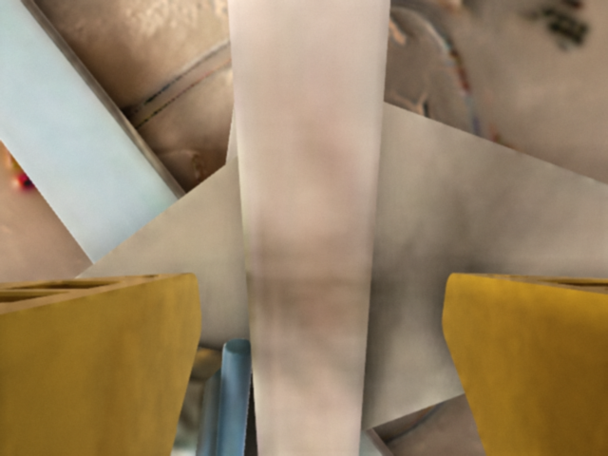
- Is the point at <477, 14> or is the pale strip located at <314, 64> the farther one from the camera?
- That would be the point at <477, 14>.
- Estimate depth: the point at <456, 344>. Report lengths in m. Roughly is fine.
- Roughly 0.07 meters from the viewpoint.
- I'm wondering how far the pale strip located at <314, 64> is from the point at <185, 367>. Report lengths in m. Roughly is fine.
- About 0.06 meters apart.
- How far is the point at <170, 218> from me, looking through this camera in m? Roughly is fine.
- Depth: 0.10 meters.
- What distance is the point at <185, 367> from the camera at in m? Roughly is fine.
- Estimated at 0.06 meters.
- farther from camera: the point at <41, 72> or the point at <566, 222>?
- The point at <41, 72> is the farther one.
